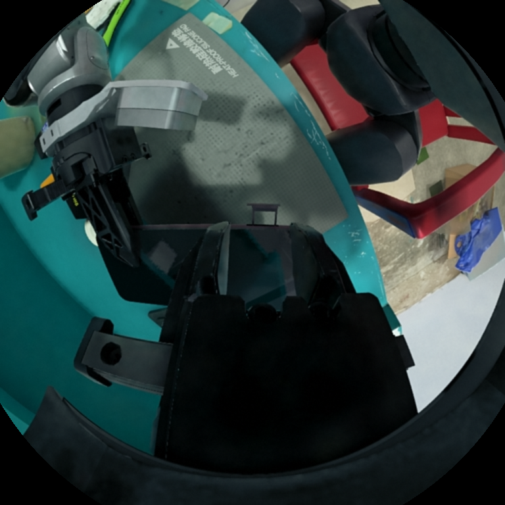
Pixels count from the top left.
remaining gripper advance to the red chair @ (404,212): 21.7 centimeters
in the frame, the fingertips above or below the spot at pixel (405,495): Above
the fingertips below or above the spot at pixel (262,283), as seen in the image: Above
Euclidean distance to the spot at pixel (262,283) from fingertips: 5.9 centimeters
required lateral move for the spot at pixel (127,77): Left
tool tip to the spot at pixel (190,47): 21.2 centimeters
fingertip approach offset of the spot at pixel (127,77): 13.6 centimeters
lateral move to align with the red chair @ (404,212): Right 31.3 centimeters
